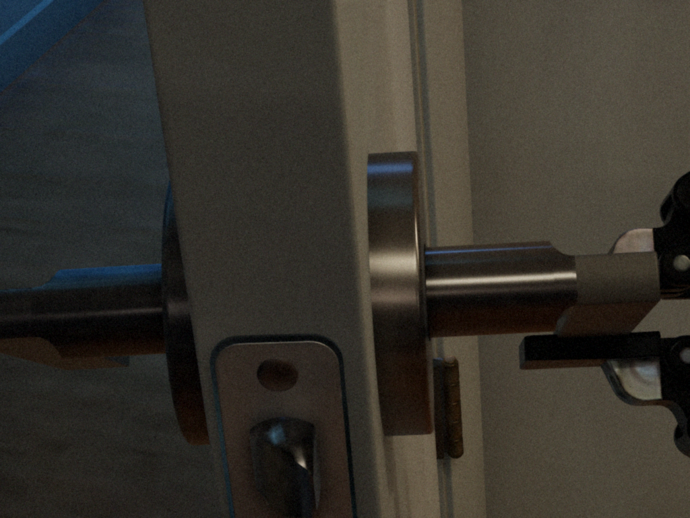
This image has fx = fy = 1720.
Query: Distance of the door located at [308, 284] relative to the spot at [178, 503]?
Result: Estimated: 1535 mm.
Query: is the door located at [308, 284] further away than 500 mm from cam
Return a boolean.
Result: False
Query: Which is the more faraway one, the spot at [78, 201] or the spot at [255, 98]?
Result: The more distant is the spot at [78, 201].
Query: What depth does the camera see the spot at [178, 503] at?
Result: The depth is 1838 mm.
Query: The spot at [596, 365] further away than the spot at [472, 224]? Return a boolean.
Result: False
Query: What's the range from the camera to the spot at [120, 400]?
Result: Somewhere near 2009 mm.
Query: How far from the spot at [78, 201] is the spot at [120, 400]?
Result: approx 504 mm
